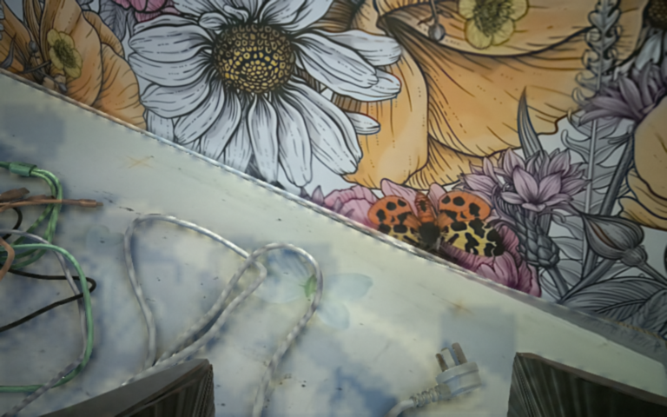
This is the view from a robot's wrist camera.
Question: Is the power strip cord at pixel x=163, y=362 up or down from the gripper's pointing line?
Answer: down

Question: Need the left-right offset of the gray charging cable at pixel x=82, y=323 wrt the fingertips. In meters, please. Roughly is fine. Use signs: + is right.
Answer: -0.18

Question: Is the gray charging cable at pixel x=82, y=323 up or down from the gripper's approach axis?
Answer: down

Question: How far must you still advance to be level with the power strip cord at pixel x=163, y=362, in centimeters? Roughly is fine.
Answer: 20

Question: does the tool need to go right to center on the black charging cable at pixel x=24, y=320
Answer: No

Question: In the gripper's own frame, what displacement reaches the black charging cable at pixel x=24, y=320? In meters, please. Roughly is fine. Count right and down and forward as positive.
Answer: (-0.21, 0.09, 0.21)

